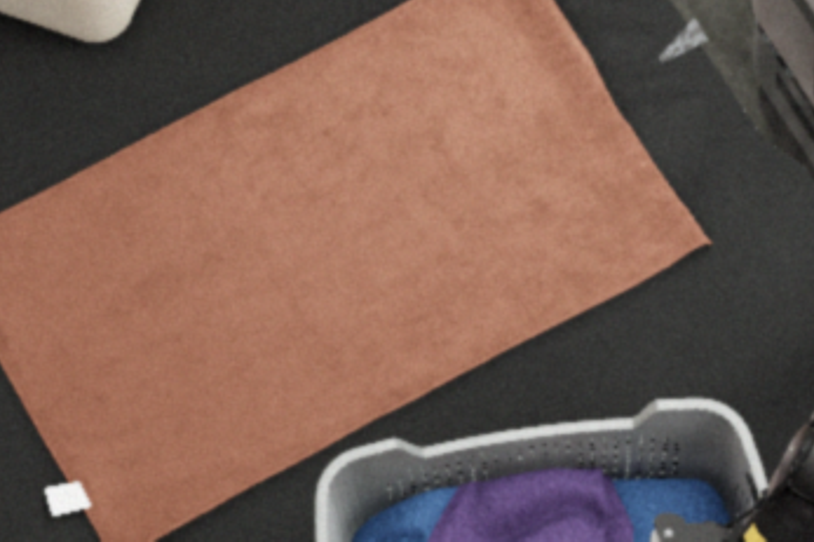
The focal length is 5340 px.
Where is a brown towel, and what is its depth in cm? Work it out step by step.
Position in the image: (390, 247)
Endpoints: (23, 404), (610, 98)
Span in the image = sqrt((610 - 23)**2 + (404 - 98)**2) = 662 px
Actual span ~ 58.6 cm
Depth = focal length * actual span / span in the image = 5340 * 58.6 / 662 = 472.7 cm
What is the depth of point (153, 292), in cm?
470.0
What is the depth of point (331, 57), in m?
4.783
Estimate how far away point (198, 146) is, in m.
4.755
